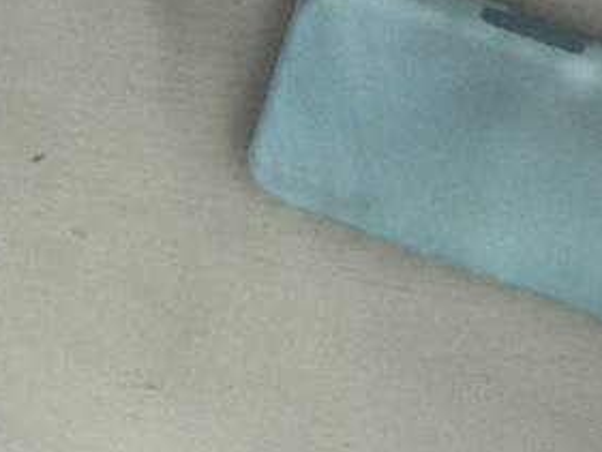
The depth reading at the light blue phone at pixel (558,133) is 21 cm.
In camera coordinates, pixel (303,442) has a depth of 39 cm.
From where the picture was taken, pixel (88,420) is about 43 cm away.
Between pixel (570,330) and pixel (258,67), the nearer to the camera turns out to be pixel (258,67).
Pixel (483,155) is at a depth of 22 cm.
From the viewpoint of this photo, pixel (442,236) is 25 cm away.
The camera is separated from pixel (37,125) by 27 cm.
